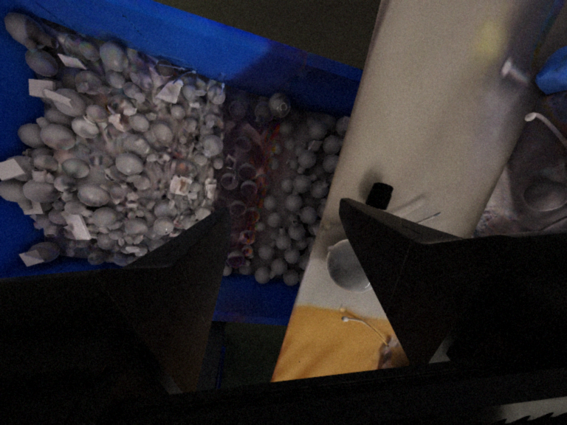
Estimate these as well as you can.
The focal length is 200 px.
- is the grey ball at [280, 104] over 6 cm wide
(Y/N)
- N.
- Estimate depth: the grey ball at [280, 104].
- 13.2 in or so.
